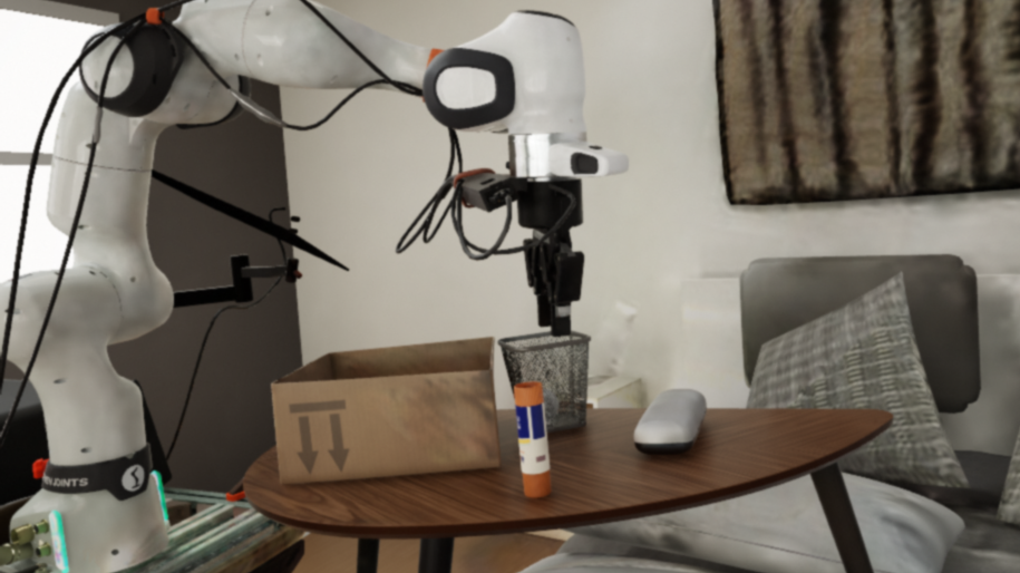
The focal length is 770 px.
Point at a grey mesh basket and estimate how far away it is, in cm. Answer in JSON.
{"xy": [563, 420], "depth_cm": 96.9}
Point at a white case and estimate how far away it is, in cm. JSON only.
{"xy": [685, 419], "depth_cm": 80.5}
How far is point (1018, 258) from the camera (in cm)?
209.7
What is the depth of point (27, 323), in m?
0.90
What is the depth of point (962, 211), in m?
2.16
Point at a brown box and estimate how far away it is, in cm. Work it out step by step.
Position in the image: (365, 402)
Opposite edges: (274, 421), (495, 402)
Size in the image = sqrt((495 - 274)^2 + (421 - 402)^2) = 222 px
Real size: about 23.5 cm
Depth = focal length * real size / size in the image = 770 * 23.5 / 222 = 81.5 cm
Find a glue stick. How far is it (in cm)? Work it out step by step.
Position in the image: (531, 444)
Opposite edges: (527, 382), (536, 473)
Size in the image = sqrt((536 - 527)^2 + (473 - 382)^2) = 91 px
Real size: about 8.4 cm
Depth = focal length * real size / size in the image = 770 * 8.4 / 91 = 71.1 cm
